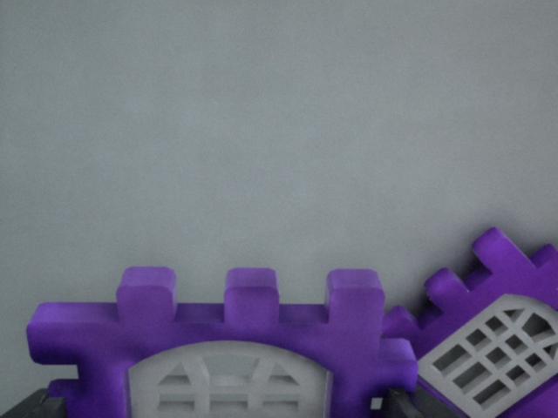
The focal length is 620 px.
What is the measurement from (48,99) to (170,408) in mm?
61

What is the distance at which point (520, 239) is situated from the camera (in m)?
0.13

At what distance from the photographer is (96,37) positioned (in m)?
0.11

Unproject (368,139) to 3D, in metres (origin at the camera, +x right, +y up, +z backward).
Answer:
(0.018, 0.014, -0.122)

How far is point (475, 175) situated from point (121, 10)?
7.6 centimetres

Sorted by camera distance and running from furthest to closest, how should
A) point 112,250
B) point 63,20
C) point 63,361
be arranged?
point 112,250 → point 63,20 → point 63,361

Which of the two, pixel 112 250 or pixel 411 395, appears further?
pixel 112 250

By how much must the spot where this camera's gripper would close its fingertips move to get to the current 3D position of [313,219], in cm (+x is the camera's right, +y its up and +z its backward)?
(1.5, 3.0, -3.4)

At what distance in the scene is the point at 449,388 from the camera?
146 mm

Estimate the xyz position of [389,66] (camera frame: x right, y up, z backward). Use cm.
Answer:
(2.1, 2.7, -11.6)

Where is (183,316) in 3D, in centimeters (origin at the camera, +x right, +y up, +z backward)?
(-1.3, -1.5, -8.4)

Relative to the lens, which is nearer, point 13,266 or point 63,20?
point 63,20

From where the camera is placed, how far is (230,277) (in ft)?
0.27

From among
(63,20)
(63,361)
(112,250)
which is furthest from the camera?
(112,250)

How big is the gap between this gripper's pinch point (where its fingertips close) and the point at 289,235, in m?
0.04

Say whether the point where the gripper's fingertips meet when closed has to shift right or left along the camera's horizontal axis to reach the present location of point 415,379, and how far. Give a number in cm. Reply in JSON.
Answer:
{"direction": "right", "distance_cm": 2.7}

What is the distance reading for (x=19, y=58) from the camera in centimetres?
11.1

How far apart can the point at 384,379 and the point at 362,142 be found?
0.166 ft

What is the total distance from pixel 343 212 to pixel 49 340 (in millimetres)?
66

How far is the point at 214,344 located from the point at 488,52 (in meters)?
0.07

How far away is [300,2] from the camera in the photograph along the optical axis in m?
0.11

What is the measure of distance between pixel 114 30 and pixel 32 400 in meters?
0.06

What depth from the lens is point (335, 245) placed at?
13.2cm

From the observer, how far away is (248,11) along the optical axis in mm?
110

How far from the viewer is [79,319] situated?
82mm

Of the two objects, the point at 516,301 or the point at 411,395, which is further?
the point at 516,301
